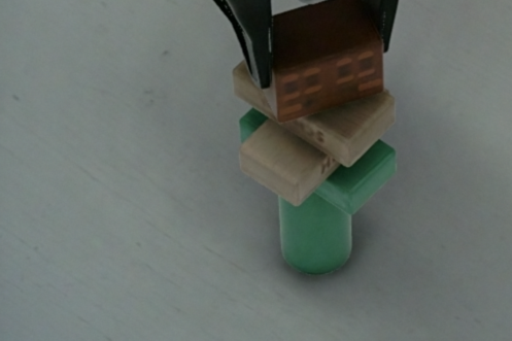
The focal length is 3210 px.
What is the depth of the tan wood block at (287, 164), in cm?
126.9
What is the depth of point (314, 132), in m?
1.280
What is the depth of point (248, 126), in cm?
131.8
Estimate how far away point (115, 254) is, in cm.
137.2
